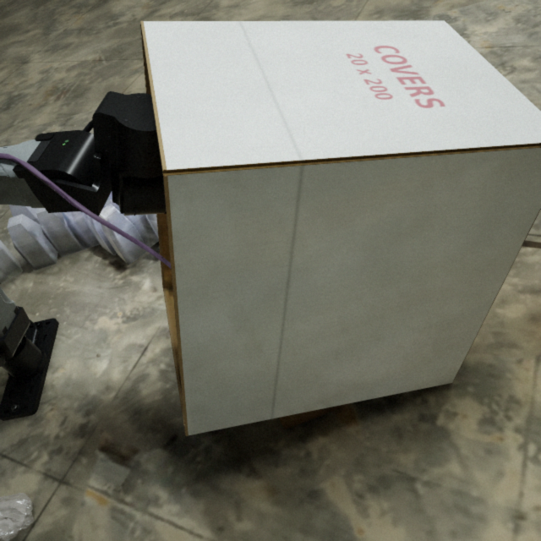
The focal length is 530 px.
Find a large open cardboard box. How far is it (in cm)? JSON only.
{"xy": [405, 159], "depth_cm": 44.3}
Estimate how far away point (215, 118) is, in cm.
44.8
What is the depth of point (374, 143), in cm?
44.7
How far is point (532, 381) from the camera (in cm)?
71.9
